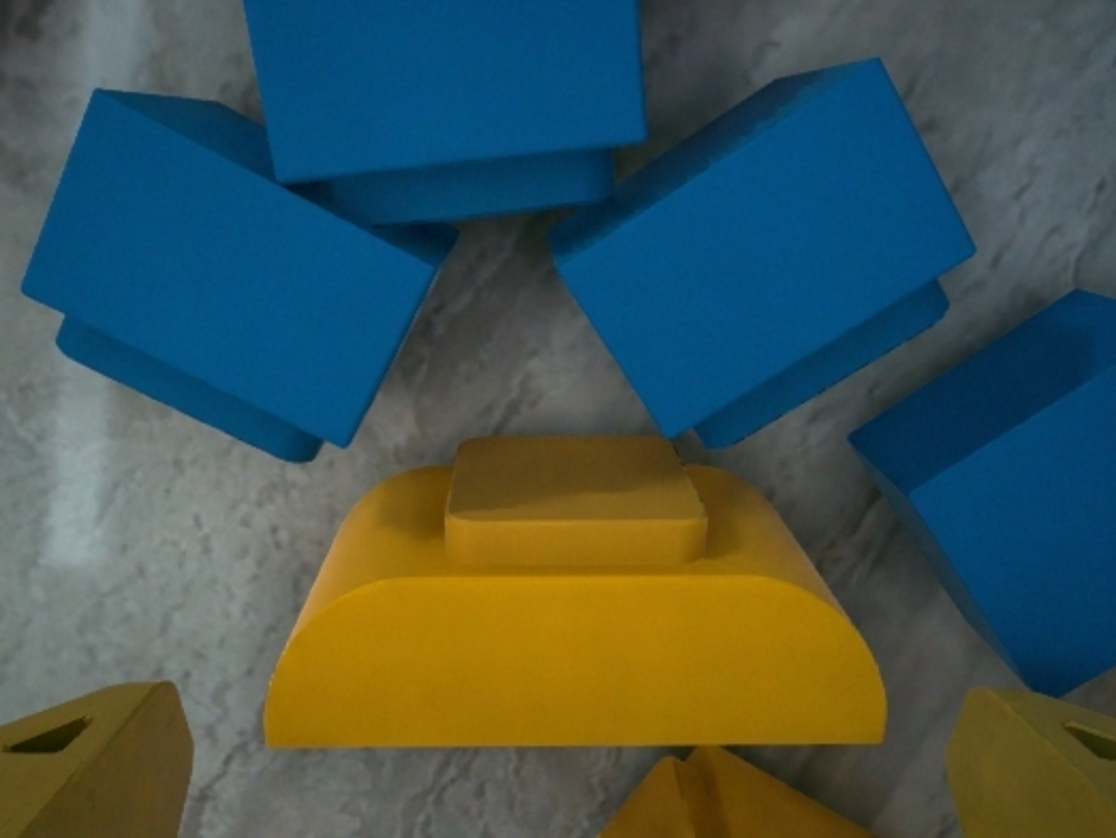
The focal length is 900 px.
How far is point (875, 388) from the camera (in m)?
0.12
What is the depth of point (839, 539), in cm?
12.2
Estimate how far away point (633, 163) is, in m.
0.11
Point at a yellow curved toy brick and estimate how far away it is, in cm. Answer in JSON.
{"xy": [657, 599], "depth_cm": 8.8}
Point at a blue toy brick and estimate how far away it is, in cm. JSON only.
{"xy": [700, 287], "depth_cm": 7.9}
